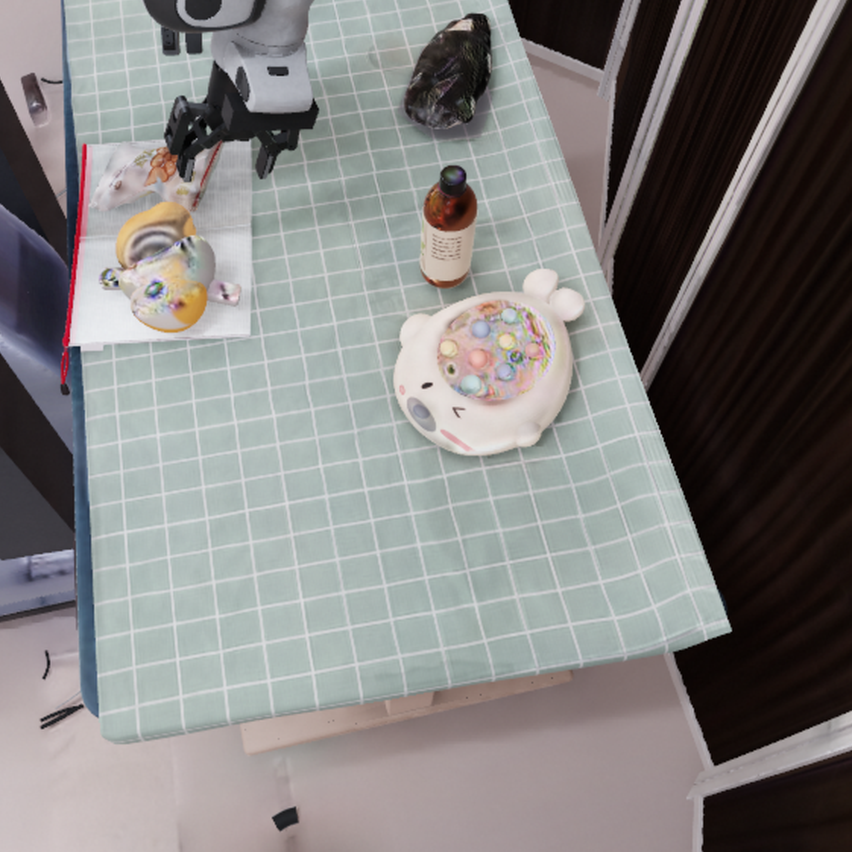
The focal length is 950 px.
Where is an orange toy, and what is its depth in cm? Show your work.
Position in the image: (160, 278)
Endpoints: (126, 223), (196, 321)
Size in pixels = sqrt((196 - 126)**2 + (321 - 223)**2) = 120 px
Physical size ~ 15.0 cm
Depth = focal length * physical size / size in pixels = 950 * 15.0 / 120 = 118.8 cm
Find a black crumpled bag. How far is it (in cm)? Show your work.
Position in the image: (445, 97)
Endpoints: (414, 63), (487, 85)
Size in pixels = sqrt((487 - 414)**2 + (85 - 63)**2) = 76 px
Physical size ~ 11.6 cm
Depth = focal length * physical size / size in pixels = 950 * 11.6 / 76 = 145.0 cm
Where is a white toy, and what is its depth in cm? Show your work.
Position in the image: (454, 368)
Endpoints: (401, 407), (570, 344)
Size in pixels = sqrt((570 - 401)**2 + (407 - 344)**2) = 180 px
Physical size ~ 21.5 cm
Depth = focal length * physical size / size in pixels = 950 * 21.5 / 180 = 113.5 cm
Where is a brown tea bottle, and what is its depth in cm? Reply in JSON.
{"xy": [448, 224], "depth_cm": 111.1}
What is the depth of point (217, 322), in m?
1.228
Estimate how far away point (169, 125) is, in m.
1.002
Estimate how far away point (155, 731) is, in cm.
100.7
